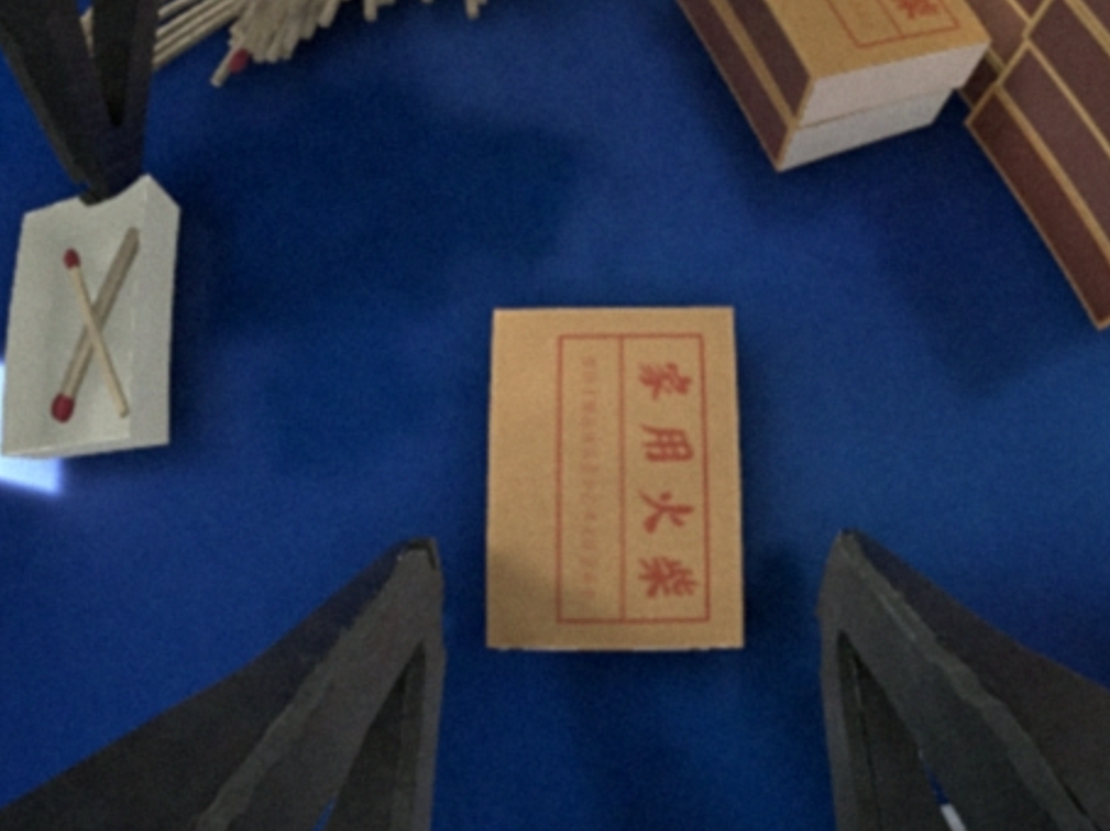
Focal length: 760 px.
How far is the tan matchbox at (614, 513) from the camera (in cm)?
10.9
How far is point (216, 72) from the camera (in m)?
0.141
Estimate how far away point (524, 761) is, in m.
0.111
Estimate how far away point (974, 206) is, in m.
0.132
